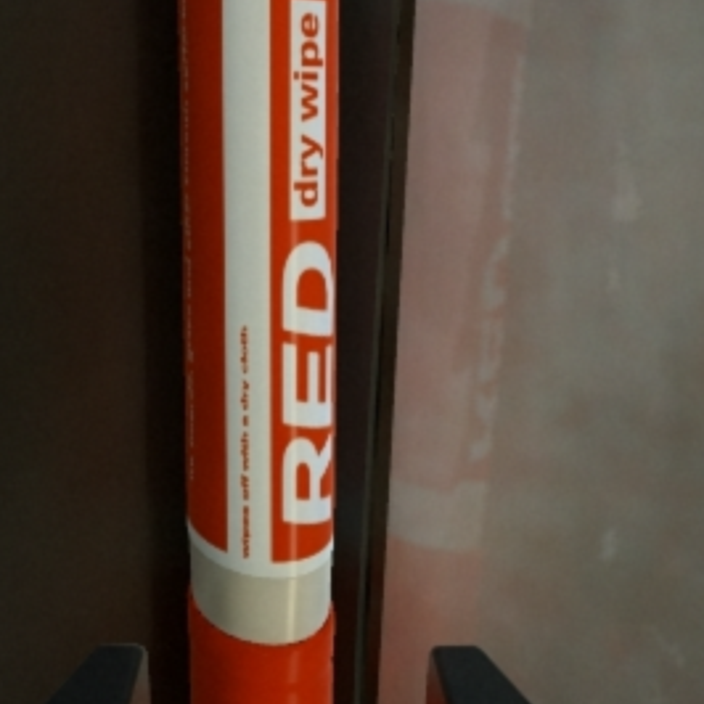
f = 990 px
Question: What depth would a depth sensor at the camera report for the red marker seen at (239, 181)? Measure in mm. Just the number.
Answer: 104

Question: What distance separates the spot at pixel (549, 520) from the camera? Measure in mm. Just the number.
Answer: 121

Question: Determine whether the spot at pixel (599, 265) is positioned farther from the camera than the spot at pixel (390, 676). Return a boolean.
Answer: False

